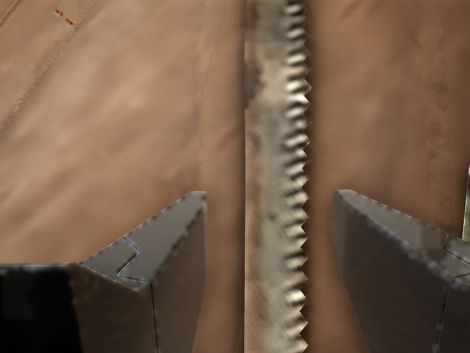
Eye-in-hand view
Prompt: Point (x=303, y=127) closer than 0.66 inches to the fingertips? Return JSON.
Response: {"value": false}

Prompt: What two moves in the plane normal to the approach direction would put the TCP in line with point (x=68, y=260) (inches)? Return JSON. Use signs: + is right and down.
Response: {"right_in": -2.3, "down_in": 0.9}

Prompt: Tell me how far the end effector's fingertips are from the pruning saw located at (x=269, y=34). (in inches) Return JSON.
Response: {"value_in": 2.2}

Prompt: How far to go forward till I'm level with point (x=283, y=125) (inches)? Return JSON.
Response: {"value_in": 0.9}

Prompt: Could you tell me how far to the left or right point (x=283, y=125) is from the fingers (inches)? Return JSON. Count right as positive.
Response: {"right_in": 0.2}

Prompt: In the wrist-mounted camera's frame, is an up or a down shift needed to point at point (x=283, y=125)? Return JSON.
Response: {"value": "up"}

